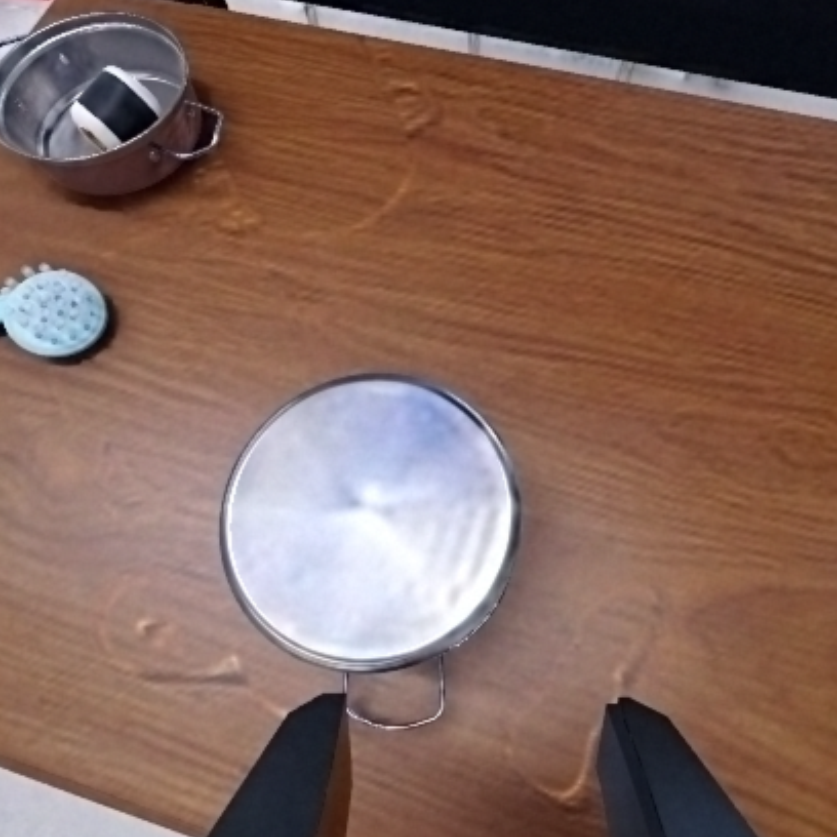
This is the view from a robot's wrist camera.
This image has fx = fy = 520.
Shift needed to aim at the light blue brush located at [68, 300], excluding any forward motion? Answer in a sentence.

18.2 centimeters left and 6.1 centimeters up should do it.

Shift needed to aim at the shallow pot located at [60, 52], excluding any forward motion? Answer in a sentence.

21.9 centimeters left and 17.6 centimeters up should do it.

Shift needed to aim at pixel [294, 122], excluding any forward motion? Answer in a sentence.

9.6 centimeters left and 14.3 centimeters up should do it.

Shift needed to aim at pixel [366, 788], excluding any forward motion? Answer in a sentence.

3.7 centimeters left and 9.2 centimeters down should do it.

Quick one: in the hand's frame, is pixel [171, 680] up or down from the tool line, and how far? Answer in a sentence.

The gripper's vertical error to pixel [171, 680], expressed in its own frame, is 6.7 centimeters down.

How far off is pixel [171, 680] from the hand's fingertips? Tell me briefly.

15.1 centimeters in a straight line.

